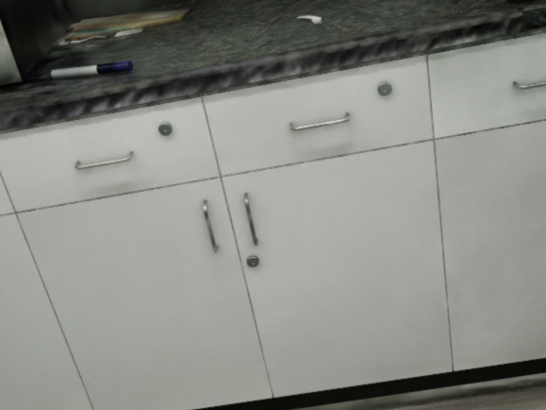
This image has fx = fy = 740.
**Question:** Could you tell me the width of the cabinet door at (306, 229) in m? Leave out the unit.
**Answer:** 0.39

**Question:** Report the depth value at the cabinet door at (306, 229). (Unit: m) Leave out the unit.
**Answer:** 1.45

